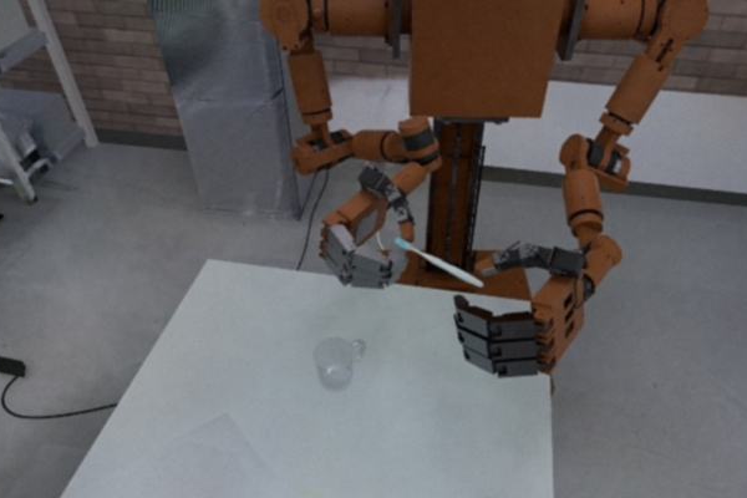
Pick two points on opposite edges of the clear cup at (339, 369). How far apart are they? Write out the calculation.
True size ≈ 10.3 cm
Edge pixels: (339, 337), (339, 392)
Size in pixels = 392 - 337 = 55 px
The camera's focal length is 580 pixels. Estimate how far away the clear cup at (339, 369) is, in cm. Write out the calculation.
Distance = focal length × true size / size in pixels = 580 × 10.3 / 55 = 108.6 cm
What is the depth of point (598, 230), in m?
1.162
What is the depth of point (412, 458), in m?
1.018
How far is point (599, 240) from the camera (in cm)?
108.2
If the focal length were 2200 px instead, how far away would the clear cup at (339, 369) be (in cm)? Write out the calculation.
Distance = focal length × true size / size in pixels = 2200 × 10.3 / 55 = 412.0 cm
